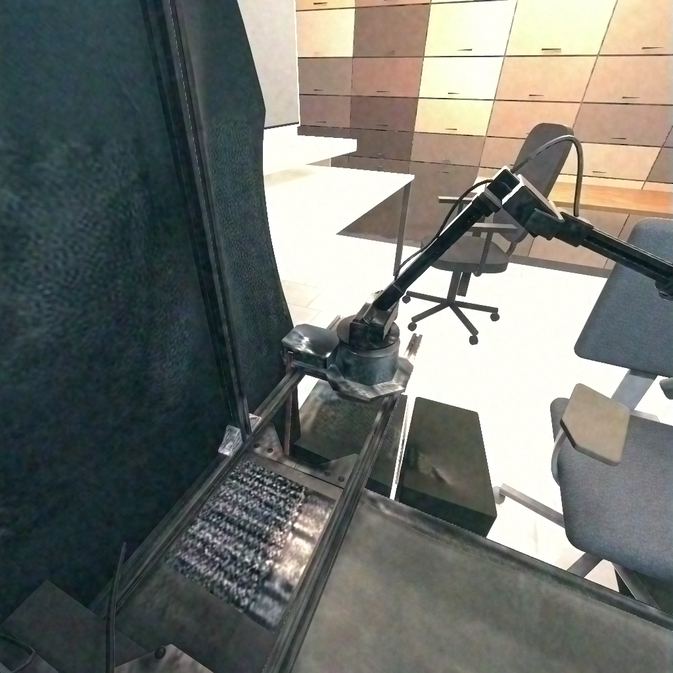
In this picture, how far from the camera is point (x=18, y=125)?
23.0 cm
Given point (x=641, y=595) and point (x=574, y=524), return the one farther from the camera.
point (x=641, y=595)
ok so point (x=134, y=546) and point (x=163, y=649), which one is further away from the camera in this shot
point (x=134, y=546)
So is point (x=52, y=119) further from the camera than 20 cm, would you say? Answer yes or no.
yes
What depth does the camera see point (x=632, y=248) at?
38.2 cm
